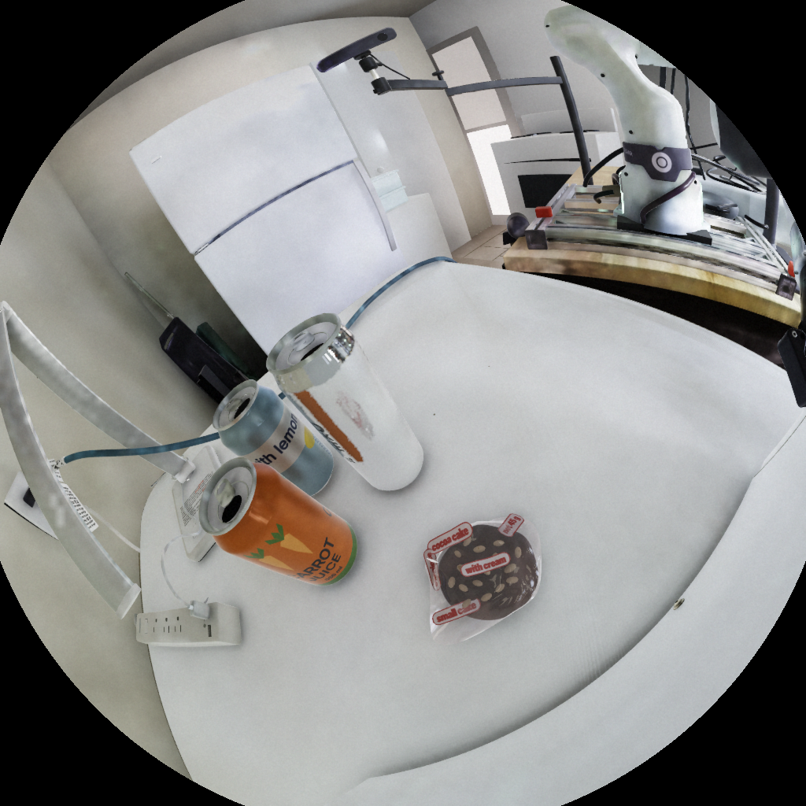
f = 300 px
> To pick up the silver can located at (345, 404), how wide is it across, in cm? No need to be exact. Tell me briefly.
5 cm wide.
> Can you tell how far the white power strip is from the camera, in cm? No need to be exact. Answer in a sentence.
Its depth is about 18 cm.
> What distance separates the white folding desk lamp located at (119, 582) from the camera, in cm? No need to be exact. Tell me briefly.
About 10 cm from the camera.
> Please determine how far apart the white folding desk lamp located at (119, 582) and the white power strip located at (206, 631) are. (Unit: cm) No need to be exact. Answer in a sentence.
That's roughly 14 cm.
